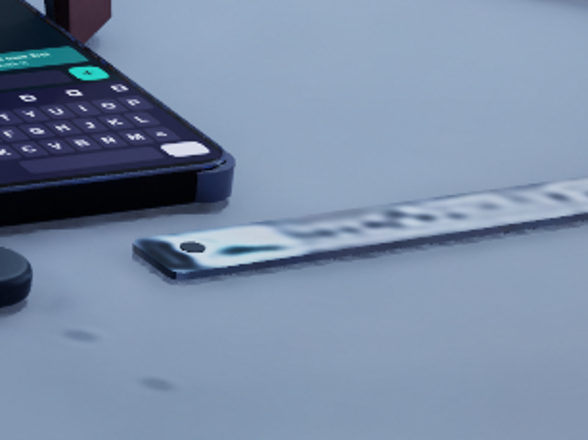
(1) What distance is the black smartphone at 52,113 from the camera at?
Solution: 1.21m
(2) Estimate the camera's range to the white ruler at 339,224.
Solution: 1.19m
(3) Range to pixel 23,111?
Solution: 1.21m
(4) Straight-line distance, the black smartphone at 52,113 to pixel 391,207?
Solution: 0.08m
(5) The white ruler at 339,224 and pixel 73,132: distance?
Solution: 0.07m
(6) Estimate the true distance between pixel 148,188 and pixel 23,111.
Solution: 0.04m
